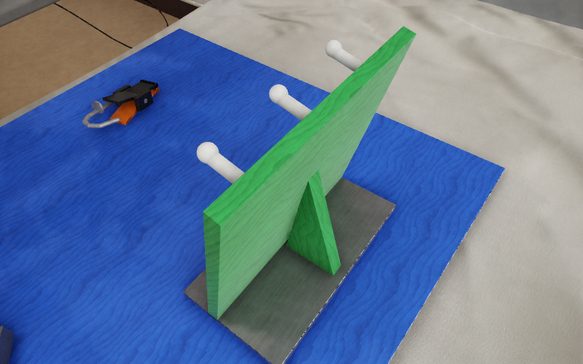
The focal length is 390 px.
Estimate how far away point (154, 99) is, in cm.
50.6
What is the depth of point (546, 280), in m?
0.337
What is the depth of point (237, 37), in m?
0.643
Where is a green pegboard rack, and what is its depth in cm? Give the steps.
Location: (269, 236)
Opposite edges: (202, 309), (404, 26)
Size in pixels = √((404 - 202)² + (309 - 26)²) = 348 px
True size ≈ 23.2 cm
Distance from the camera = focal length × true size / size in pixels = 390 × 23.2 / 348 = 26.0 cm
